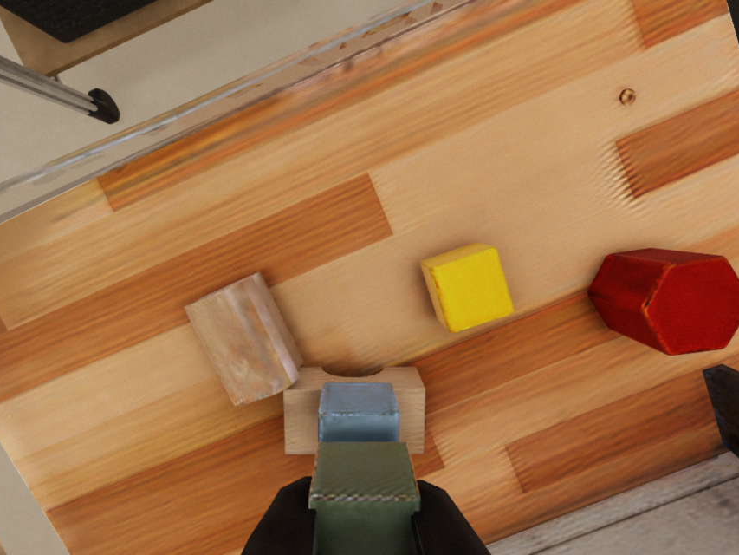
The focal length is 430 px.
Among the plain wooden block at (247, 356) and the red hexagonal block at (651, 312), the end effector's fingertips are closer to the plain wooden block.
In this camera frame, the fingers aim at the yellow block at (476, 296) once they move up.
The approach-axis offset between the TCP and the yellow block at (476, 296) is 55 mm.
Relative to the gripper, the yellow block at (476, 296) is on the right.
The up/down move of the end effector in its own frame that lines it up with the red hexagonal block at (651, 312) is 52 mm up.
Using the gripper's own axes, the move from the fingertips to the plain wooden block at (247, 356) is 47 mm left, 31 mm up and 55 mm forward.
